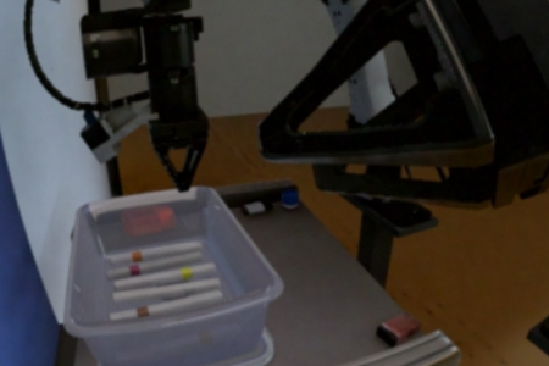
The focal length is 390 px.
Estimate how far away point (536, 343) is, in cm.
28.0
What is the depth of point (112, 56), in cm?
38.4
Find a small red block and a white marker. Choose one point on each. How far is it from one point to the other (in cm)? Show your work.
Small red block: pixel (395, 333), depth ≈ 33.8 cm
White marker: pixel (165, 254), depth ≈ 49.9 cm
Offset across the image ≈ 25.5 cm
Depth offset = 49.9 − 33.8 = 16.1 cm
Total distance = √(offset across the image² + depth offset²) = √(25.5² + 16.1²) = 30.2 cm
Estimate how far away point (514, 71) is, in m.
0.104
